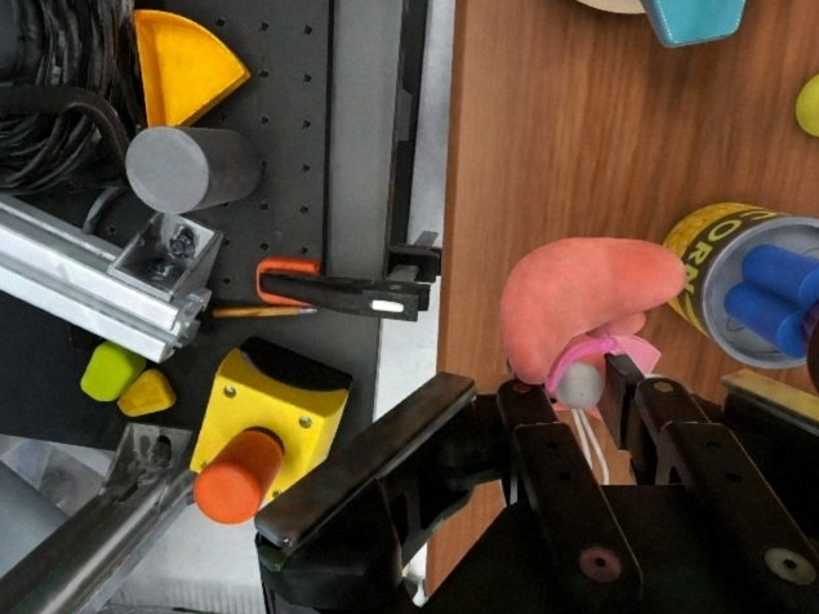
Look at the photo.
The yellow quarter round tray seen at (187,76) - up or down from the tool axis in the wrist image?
up

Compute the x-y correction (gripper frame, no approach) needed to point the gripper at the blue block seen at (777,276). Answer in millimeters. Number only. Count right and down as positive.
[85, -22]

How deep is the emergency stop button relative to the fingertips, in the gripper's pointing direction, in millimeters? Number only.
95

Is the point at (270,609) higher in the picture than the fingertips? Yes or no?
No.

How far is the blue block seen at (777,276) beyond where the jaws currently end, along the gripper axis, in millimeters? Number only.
30

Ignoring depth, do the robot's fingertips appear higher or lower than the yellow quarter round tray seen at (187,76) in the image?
Lower.

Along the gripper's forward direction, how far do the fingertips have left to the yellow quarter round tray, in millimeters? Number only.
143

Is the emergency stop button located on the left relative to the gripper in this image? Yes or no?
Yes.

